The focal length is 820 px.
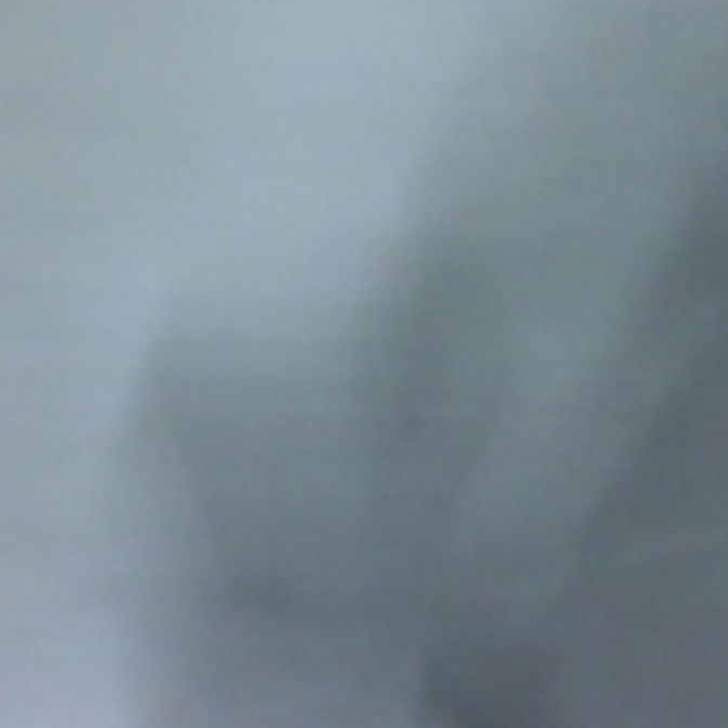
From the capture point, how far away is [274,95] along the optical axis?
104mm

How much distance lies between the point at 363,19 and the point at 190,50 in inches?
0.84

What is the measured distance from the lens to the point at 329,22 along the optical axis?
0.099m

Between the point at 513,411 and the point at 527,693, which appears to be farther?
the point at 527,693

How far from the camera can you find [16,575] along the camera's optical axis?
0.148 metres

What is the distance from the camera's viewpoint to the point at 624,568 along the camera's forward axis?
129mm

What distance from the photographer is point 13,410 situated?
0.434ft

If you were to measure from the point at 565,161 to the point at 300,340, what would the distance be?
0.045 meters

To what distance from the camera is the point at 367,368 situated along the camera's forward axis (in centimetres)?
12.0

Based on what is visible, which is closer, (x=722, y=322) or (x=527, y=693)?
(x=722, y=322)

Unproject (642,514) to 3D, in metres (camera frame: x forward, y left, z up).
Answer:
(0.124, -0.044, -0.024)

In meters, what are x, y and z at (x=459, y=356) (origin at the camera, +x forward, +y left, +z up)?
(0.116, -0.014, 0.001)

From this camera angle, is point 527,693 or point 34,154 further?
point 527,693

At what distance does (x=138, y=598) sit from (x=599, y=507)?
80 millimetres

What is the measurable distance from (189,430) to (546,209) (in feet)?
0.207

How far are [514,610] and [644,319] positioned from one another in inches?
2.23

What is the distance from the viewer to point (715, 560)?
125 mm

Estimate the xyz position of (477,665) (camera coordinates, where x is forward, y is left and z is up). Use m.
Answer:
(0.143, -0.020, -0.054)

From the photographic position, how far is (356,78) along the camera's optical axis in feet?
0.334

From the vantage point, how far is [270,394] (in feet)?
0.408

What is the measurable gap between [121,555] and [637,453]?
0.086 m
